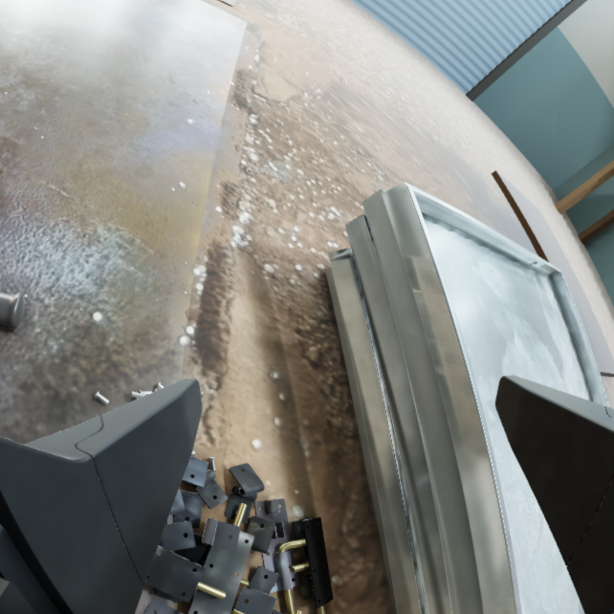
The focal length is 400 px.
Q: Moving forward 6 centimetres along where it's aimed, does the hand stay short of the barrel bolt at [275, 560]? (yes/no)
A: yes
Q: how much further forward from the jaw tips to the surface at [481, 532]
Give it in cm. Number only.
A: 8.1
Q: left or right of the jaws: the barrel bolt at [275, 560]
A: left
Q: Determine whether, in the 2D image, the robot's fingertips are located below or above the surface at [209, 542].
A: above
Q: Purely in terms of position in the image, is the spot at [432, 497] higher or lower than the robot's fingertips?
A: lower
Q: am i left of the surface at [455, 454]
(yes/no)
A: yes
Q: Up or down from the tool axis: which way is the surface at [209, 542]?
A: down
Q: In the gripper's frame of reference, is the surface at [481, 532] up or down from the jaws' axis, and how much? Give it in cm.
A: down by 15.9
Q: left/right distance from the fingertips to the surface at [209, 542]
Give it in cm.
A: left by 8.0
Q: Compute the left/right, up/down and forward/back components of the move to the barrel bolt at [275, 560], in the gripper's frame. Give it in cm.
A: left by 3.8, then down by 20.6, then forward by 10.2
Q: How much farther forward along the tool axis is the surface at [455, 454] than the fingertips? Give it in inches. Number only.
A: 4.9
